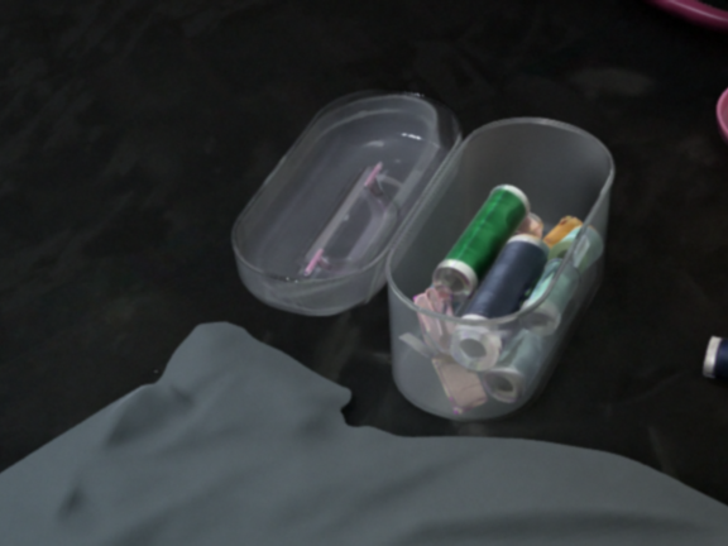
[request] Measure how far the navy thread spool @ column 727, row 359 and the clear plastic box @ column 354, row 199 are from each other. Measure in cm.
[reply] 16.4 centimetres
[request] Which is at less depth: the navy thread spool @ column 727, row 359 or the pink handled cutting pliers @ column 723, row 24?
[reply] the navy thread spool
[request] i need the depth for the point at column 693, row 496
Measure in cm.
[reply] 77.1 centimetres
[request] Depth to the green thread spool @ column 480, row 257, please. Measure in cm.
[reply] 83.9 centimetres
